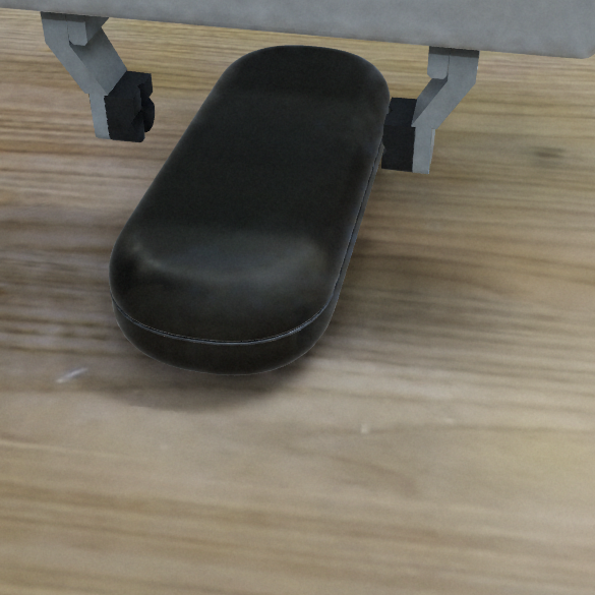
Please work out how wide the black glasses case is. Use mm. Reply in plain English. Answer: Measured across, the black glasses case comes to 63 millimetres.
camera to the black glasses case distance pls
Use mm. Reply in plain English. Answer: The black glasses case sits 316 millimetres from the camera.
